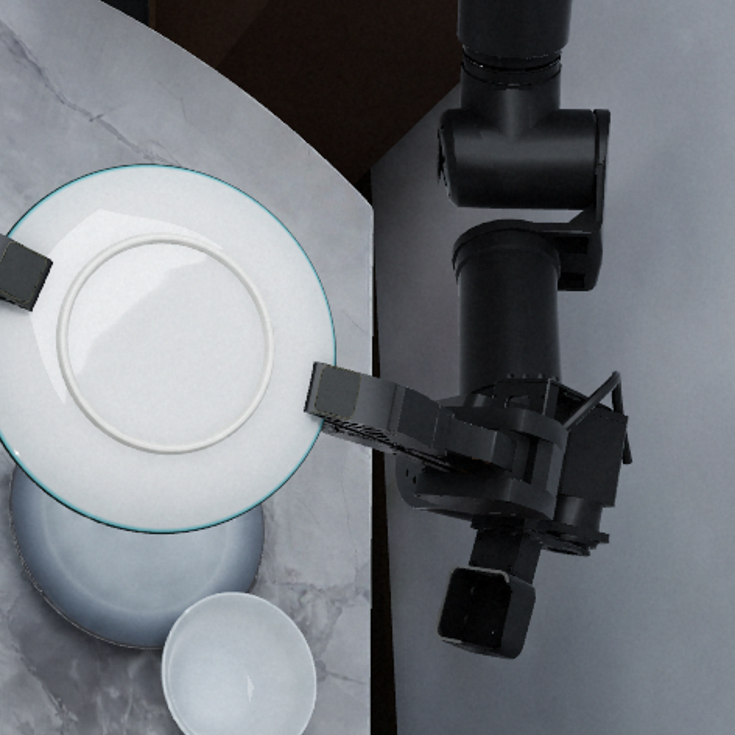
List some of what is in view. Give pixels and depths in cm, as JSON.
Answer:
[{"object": "small white bowl", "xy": [262, 706], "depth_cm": 107.0}, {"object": "teal-rimmed white plate", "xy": [154, 324], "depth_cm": 73.2}]

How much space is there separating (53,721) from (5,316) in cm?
40.6

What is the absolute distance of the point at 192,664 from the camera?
106.2 centimetres

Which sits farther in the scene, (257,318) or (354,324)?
(354,324)

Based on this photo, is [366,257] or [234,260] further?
[366,257]

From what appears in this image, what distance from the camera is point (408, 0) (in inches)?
74.07

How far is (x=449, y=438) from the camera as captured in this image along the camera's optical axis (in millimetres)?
810

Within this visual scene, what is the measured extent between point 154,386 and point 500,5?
1.566ft

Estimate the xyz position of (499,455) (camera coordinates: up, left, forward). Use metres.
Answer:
(-0.049, -0.074, 0.826)

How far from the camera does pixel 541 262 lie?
109.8 centimetres

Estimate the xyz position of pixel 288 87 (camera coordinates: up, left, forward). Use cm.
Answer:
(38.8, 10.9, 204.2)

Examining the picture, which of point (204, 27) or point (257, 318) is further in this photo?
point (204, 27)

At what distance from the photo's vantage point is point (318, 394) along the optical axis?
2.492 feet

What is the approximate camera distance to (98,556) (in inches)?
42.04

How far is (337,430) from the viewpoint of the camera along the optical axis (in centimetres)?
80.1

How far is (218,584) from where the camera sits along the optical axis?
109.9cm

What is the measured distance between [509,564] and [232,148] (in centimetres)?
54.5

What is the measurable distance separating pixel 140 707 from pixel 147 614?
0.218 ft
